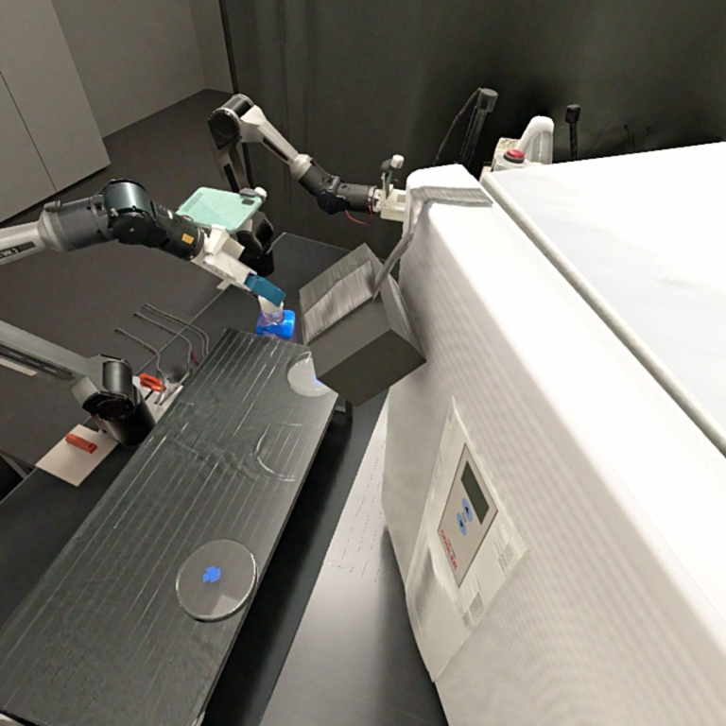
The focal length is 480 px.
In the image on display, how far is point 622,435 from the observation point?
164 mm

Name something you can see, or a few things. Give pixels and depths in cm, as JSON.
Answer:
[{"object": "dark grey block", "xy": [344, 357], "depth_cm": 29.0}, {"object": "clear petri dish lid", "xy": [203, 586], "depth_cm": 55.8}]

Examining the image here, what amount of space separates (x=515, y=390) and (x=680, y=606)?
0.299 ft

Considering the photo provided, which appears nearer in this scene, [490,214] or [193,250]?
[490,214]

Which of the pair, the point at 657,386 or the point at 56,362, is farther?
the point at 56,362

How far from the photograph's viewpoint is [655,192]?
0.280 meters

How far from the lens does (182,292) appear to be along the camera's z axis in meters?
1.252

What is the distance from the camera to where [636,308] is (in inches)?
8.29

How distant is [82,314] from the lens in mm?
2228

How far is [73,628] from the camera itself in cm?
53.6

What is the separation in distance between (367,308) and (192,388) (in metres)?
0.567

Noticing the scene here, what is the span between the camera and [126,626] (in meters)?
0.539

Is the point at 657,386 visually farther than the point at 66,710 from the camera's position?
No

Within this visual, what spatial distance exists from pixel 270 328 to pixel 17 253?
401 mm

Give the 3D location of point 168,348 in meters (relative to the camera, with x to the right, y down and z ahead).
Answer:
(-0.432, -0.033, 1.061)

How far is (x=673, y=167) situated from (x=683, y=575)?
26.9 centimetres

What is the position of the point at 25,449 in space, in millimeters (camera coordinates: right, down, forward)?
(-622, 160, 881)

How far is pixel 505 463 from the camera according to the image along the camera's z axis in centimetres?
22.4
